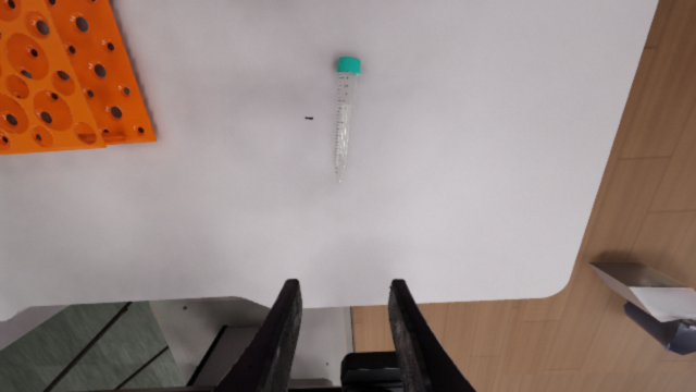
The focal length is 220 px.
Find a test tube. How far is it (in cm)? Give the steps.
Pixel: (344, 96)
Edges: (337, 185), (348, 72)
Apparent size = √((348 − 337)² + (185 − 72)²) = 114 px
Real size ≈ 10.6 cm
Distance = focal length × real size / apparent size = 220 × 10.6 / 114 = 20.5 cm
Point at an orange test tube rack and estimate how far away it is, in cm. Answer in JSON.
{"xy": [75, 122], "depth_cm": 17.3}
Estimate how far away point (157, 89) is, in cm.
21.6
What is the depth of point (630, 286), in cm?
98.4
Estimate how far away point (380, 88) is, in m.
0.21
